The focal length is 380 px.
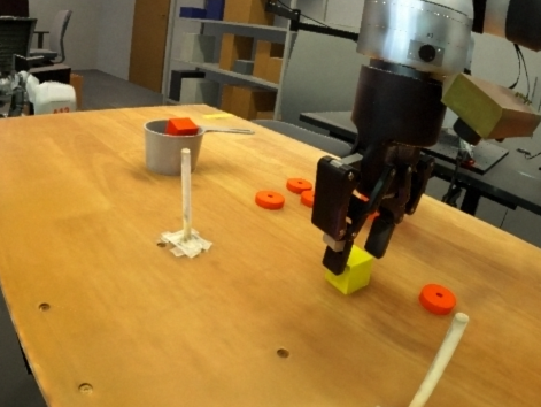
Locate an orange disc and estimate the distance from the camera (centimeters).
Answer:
(438, 301), 32.5 centimeters

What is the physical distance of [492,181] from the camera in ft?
2.133

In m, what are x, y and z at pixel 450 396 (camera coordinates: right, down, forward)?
(0.136, 0.142, 0.235)

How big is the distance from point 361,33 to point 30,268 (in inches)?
12.82

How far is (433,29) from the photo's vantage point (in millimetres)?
220

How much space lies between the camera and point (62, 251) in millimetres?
301

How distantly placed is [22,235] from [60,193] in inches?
3.85

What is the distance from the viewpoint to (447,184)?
2.041m

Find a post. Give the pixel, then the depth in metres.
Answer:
(185, 238), 0.356 metres

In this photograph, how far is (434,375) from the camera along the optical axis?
170 mm

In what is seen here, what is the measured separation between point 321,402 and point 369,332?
3.40 inches

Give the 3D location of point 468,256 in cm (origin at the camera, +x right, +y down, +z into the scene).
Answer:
(25.0, 7.1, 43.4)

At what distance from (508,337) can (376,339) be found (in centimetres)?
14.5

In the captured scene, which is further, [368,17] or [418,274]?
[418,274]

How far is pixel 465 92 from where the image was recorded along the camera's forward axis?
0.617 ft

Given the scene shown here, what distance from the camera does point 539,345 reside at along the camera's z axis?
29.0 centimetres

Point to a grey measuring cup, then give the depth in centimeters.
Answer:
(168,159), 48.3 centimeters

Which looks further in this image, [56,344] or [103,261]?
[103,261]

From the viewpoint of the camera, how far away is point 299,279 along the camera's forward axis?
34.2 centimetres

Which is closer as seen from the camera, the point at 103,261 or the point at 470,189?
the point at 103,261
